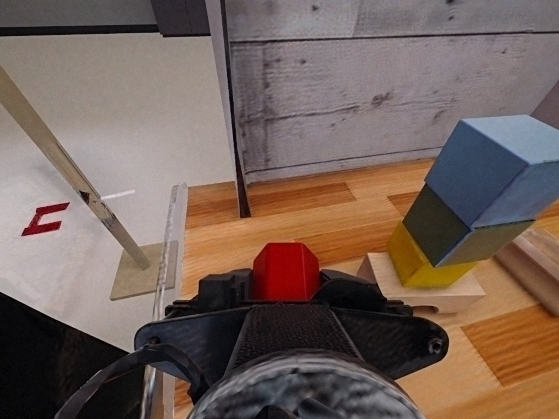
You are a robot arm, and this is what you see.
Between the blue cube seen at x=483, y=157 and the spot at pixel x=278, y=203, the distance is 0.159 meters.
The distance from the spot at pixel x=245, y=262 to the green cube seen at x=441, y=229 is 0.127 meters.
A straight line from the spot at pixel x=31, y=347 to the spot at pixel x=221, y=217 would be 0.265 meters long.
Of the spot at pixel x=18, y=390 and the green cube seen at x=441, y=229, the more distant from the viewpoint is the spot at pixel x=18, y=390.
The depth of the blue cube seen at x=483, y=157 is 0.078 meters.
